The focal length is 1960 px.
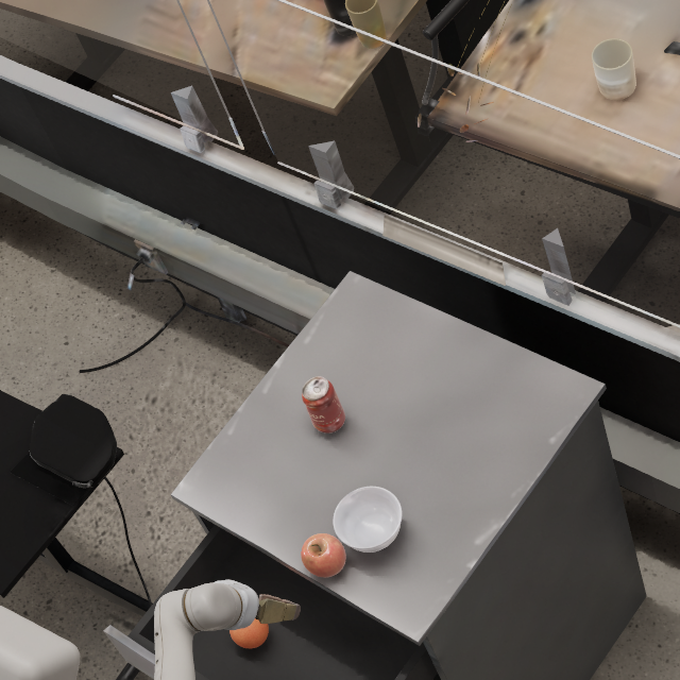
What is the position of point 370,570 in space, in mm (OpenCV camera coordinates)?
(56, 425, 3625)

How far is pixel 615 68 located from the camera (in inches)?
163.27

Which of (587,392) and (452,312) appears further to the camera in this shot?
(452,312)

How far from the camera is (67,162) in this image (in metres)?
4.934

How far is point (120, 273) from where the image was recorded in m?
5.305

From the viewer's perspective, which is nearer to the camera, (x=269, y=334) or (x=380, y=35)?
(x=380, y=35)

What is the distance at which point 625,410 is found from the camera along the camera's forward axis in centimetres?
418.2

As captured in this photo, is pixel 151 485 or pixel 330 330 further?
pixel 151 485

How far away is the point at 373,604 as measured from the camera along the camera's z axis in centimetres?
358.6

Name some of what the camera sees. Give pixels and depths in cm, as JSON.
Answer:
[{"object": "white bowl", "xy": [354, 514], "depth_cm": 366.5}, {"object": "red apple", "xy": [316, 553], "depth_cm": 359.4}, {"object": "pale tumbler", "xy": [611, 81], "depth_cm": 418.2}, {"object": "black rounded slab", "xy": [68, 442], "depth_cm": 420.3}, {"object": "red soda can", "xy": [326, 411], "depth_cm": 373.9}]

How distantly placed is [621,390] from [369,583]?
2.660 feet

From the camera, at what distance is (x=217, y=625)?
3.346 m

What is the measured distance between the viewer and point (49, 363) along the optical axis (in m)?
5.195

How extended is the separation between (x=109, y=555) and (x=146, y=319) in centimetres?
69.4

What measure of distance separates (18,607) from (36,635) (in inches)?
67.56

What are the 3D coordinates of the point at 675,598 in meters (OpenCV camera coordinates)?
(0.753, 0.581, 4.413)

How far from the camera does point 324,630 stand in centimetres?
384.6

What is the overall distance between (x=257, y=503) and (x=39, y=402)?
1516 mm
